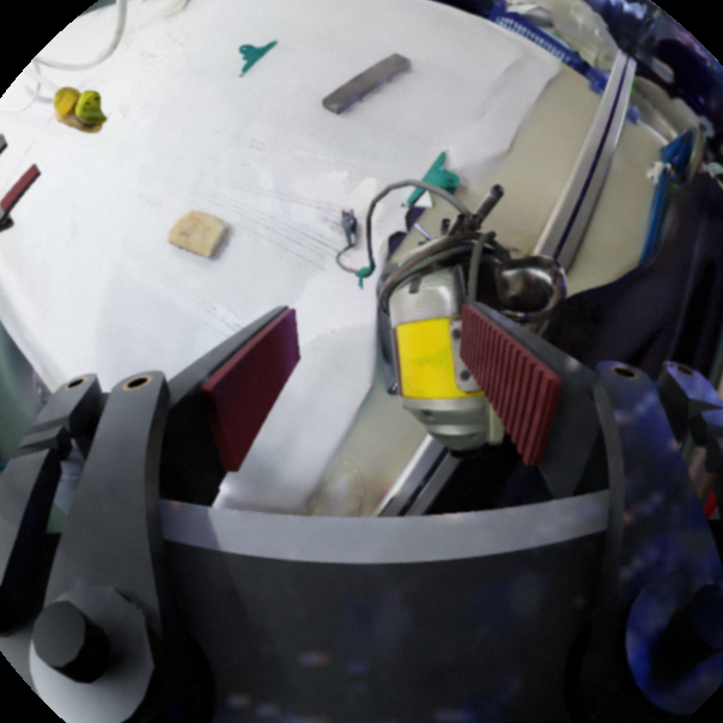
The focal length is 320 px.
Operator: Find the depth of the black rounded lobe seen at (520, 283).
Robot: 18.3 cm
Operator: I'd like the distance from the camera to the aluminium rail seen at (571, 234).
Robot: 49.5 cm
Operator: Range to the tan block seen at (199, 232)?
Robot: 51.8 cm
